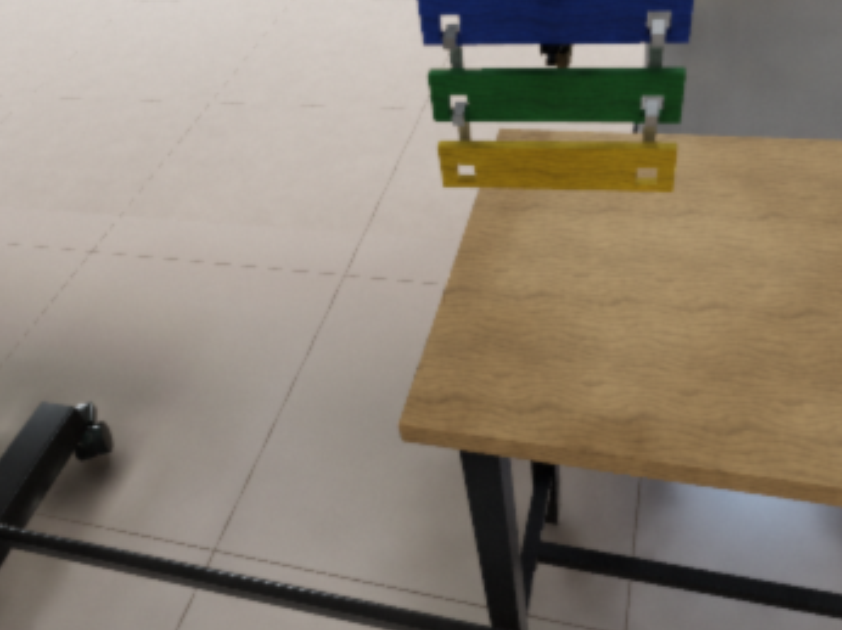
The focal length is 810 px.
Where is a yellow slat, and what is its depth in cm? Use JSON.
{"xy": [543, 164], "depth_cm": 55.7}
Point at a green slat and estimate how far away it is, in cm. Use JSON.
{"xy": [624, 91], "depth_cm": 50.5}
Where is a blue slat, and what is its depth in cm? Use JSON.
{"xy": [582, 15], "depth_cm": 47.6}
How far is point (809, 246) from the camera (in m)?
0.625
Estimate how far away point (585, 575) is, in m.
1.114
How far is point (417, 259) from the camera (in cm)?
162.5
